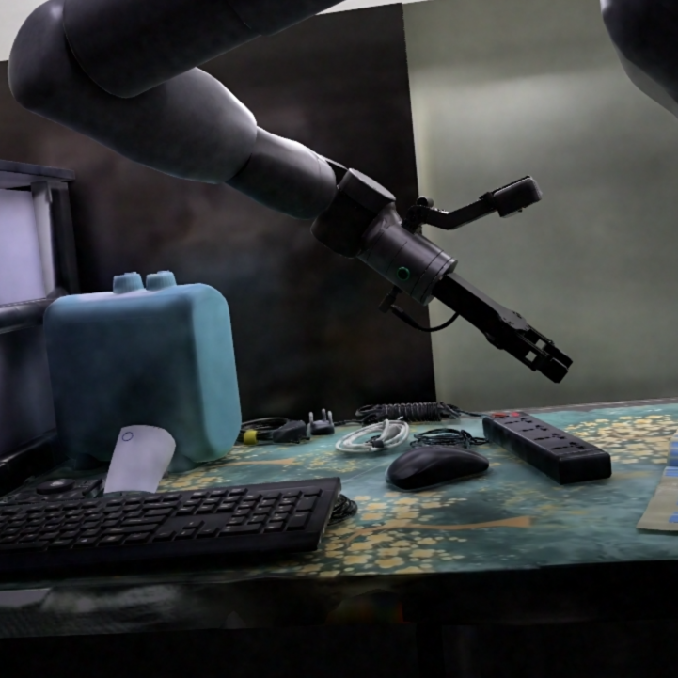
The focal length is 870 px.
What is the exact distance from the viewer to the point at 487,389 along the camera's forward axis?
3.921 feet

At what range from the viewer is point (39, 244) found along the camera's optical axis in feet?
3.934

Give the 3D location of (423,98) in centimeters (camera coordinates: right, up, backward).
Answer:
(11.3, 32.2, -116.1)

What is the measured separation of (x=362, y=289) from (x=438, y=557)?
1.892 ft

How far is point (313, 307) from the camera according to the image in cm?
121.2

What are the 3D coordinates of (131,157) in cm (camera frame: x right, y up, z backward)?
(-16.6, 14.5, -69.6)

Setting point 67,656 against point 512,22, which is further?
point 67,656

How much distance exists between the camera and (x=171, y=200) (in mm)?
1226

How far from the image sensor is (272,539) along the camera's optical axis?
695 millimetres

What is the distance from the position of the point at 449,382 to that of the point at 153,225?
47.3 centimetres

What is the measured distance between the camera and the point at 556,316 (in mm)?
1168

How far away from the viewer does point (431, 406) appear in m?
1.151

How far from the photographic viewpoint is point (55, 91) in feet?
2.030

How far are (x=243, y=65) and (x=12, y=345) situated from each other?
19.01 inches

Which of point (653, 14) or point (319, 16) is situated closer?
point (653, 14)

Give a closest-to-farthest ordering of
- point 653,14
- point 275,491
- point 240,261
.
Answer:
point 653,14
point 275,491
point 240,261

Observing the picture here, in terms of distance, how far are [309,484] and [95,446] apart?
1.295 ft
